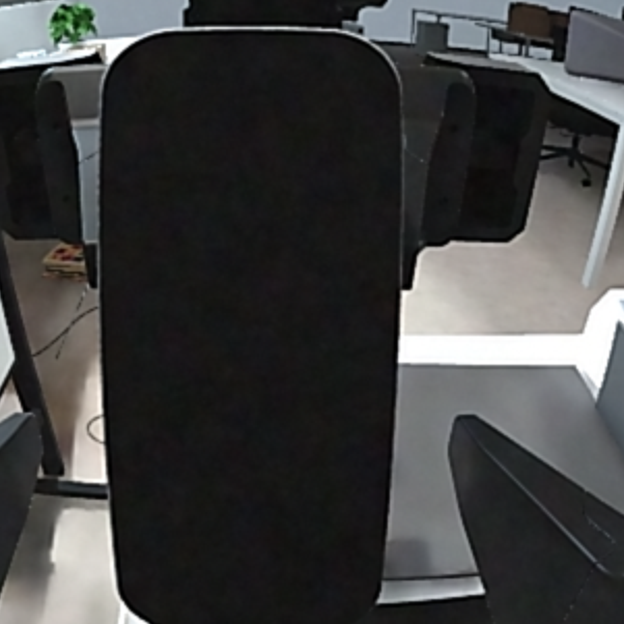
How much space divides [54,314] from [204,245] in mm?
1979

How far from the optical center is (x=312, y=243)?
102mm

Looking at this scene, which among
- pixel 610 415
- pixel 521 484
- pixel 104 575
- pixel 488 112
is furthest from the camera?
pixel 104 575

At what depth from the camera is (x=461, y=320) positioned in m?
1.98

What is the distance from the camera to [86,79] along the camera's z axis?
0.15 meters

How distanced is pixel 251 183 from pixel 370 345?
0.04 meters

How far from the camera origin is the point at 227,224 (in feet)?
0.33

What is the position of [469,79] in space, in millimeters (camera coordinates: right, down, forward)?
(48, -68, 158)

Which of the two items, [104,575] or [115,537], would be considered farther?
[104,575]

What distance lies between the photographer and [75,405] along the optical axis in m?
1.50

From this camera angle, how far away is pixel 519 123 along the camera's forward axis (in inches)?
7.16

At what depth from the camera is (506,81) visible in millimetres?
165

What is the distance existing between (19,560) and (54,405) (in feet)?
1.72

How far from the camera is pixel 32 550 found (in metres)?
1.08

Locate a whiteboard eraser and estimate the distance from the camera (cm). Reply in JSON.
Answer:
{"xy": [251, 479], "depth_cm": 10.6}

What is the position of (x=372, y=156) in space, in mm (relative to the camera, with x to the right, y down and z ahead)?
(11, -28, 101)

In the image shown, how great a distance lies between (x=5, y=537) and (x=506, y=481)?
9.1 cm

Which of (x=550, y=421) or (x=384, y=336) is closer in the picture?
(x=384, y=336)
